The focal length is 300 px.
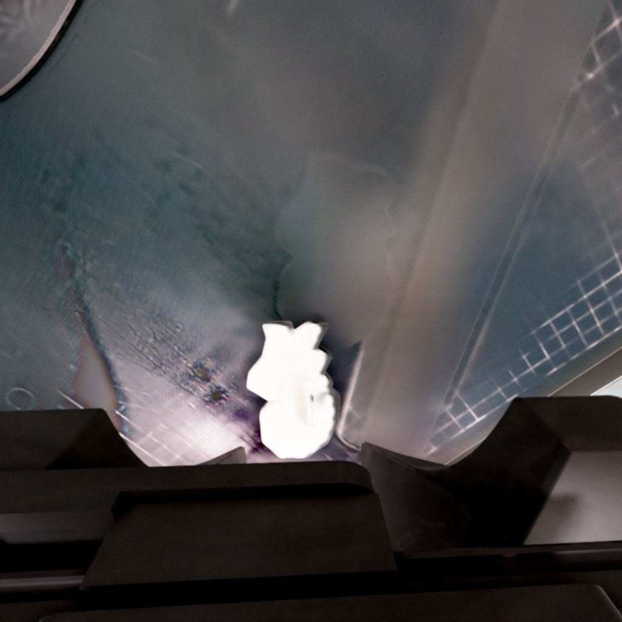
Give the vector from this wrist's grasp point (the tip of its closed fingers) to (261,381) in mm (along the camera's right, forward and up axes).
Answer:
(-21, 2, 34)

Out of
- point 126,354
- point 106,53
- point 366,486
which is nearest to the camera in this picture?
point 366,486

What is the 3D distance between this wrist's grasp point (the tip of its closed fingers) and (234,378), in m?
0.05

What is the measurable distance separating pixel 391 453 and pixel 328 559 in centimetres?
9.5

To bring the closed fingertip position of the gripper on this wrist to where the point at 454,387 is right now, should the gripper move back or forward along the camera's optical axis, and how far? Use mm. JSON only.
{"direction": "forward", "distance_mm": 20}

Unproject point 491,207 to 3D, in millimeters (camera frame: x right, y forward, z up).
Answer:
(82, 137, 47)

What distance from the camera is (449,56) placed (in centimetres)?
11.6

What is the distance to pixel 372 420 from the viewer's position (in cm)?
17.2

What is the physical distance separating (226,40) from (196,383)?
0.14 m

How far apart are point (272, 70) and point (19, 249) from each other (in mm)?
126

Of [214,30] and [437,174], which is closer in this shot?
[214,30]

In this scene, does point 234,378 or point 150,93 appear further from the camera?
point 234,378

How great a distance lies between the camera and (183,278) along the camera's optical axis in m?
0.14

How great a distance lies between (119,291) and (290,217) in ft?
0.28

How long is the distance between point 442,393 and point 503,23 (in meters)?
0.17

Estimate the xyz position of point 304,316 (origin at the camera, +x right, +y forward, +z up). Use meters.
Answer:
(-0.003, 0.147, -0.003)

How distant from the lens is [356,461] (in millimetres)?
182

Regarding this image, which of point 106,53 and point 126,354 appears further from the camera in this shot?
point 126,354

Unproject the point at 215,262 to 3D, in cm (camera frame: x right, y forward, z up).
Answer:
(-4.3, 13.5, 2.2)

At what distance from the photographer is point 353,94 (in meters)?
0.12

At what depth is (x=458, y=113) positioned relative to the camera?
12.3 cm

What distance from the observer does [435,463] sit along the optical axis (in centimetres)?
9.5

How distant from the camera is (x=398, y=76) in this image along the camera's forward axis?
116mm

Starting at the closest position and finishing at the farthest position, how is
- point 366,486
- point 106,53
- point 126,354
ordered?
point 366,486
point 106,53
point 126,354

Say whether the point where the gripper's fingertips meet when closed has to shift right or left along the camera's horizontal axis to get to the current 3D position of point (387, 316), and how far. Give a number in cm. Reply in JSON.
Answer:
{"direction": "right", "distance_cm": 4.2}

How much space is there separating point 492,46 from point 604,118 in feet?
0.20

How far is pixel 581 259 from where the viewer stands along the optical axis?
0.489ft
